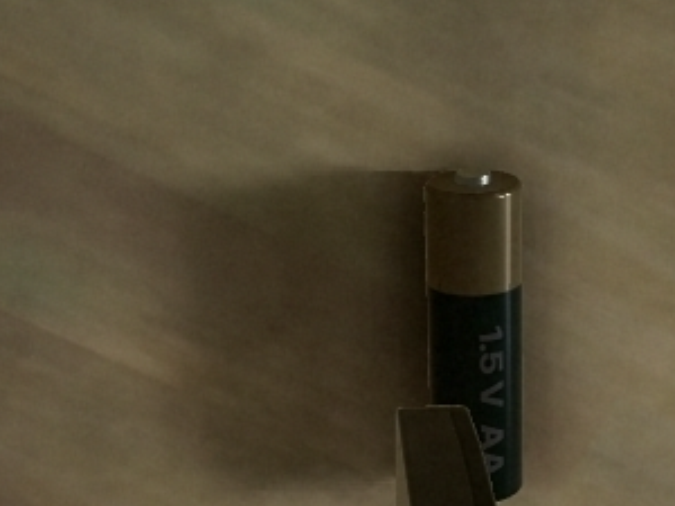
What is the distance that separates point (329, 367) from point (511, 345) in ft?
0.100

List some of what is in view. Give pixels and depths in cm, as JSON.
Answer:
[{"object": "battery", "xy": [471, 291], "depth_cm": 23.9}]

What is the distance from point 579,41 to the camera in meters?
0.243

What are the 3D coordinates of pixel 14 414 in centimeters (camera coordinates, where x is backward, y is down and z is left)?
(-26.0, 2.5, 5.0)

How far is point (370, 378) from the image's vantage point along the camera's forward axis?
0.259 m

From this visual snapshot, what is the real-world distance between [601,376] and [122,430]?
0.075m

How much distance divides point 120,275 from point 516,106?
64 millimetres

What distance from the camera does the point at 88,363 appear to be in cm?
25.7

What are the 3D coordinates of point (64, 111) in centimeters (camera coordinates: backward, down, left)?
(-24.5, -2.1, 4.0)

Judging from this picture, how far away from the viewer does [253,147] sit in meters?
0.247

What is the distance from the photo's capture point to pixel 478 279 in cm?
23.9

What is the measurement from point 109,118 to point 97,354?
1.46 inches

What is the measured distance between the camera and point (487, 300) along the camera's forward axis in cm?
24.0

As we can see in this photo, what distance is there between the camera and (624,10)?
24.2cm

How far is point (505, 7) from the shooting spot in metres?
0.242
